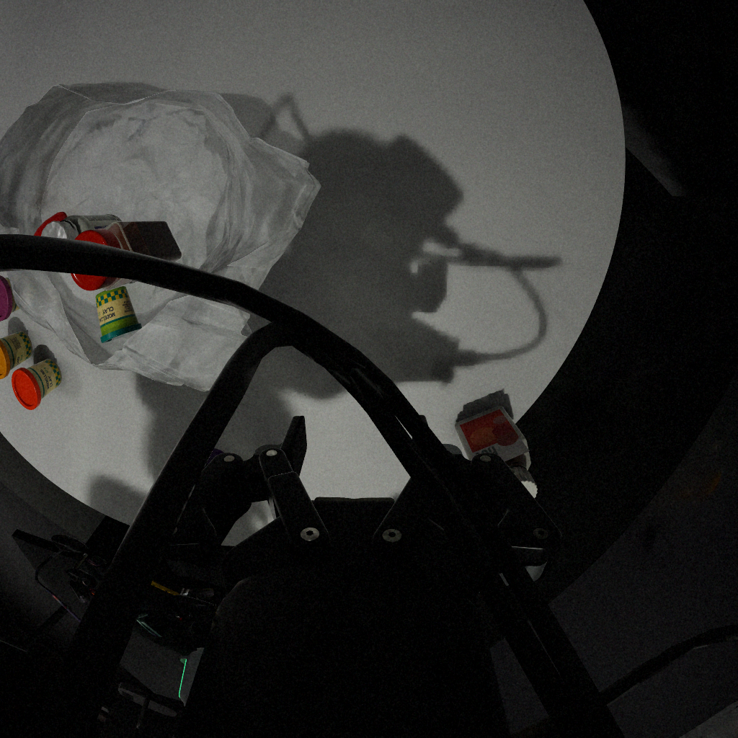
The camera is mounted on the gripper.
What is the lateral distance, with direction, from the gripper tips to the orange lid clay tub seen at (22, 342)? Use cm.
left by 42.1
Should the end effector go left or right so it's aligned with the small green tub seen at (107, 304)?
left
Need the left-right offset of the surface at (516, 297) wrt the fingertips. Use cm.
right by 14.4
Would you say the surface at (465, 120) is less than 55 cm from the gripper's fingertips? (yes/no)
Yes
Check whether the surface at (603, 173) sits less than 40 cm away from the jaw tips. (yes/no)
Yes
